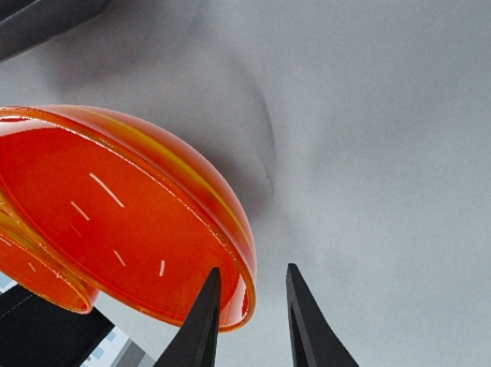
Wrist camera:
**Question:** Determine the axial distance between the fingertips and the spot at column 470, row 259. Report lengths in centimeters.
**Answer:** 1.0

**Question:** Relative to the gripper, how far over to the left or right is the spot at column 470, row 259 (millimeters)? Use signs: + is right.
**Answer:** 110

